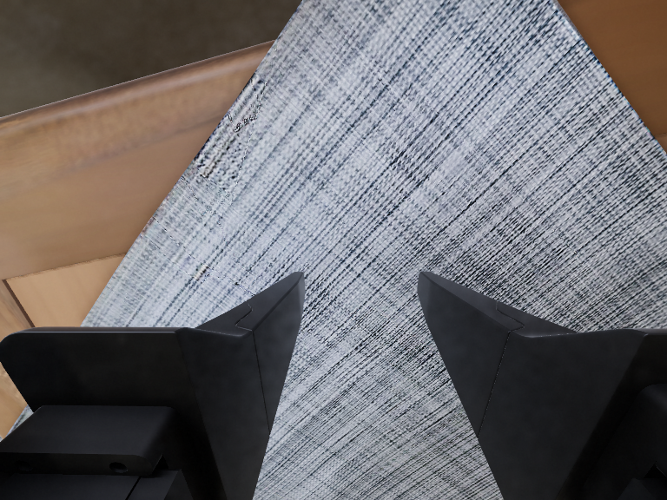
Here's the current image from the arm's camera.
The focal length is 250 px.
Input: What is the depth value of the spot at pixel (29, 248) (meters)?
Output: It's roughly 0.150 m from the lens.
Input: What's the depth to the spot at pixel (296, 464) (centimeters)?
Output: Roughly 19.6 cm.
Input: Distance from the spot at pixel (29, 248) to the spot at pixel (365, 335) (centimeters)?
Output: Estimated: 20.9 cm.
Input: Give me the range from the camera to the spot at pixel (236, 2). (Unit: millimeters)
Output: The camera is 200 mm from the spot at pixel (236, 2).
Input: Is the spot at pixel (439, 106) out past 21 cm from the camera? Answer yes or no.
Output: no
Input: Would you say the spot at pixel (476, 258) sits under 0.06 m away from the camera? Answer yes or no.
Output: no
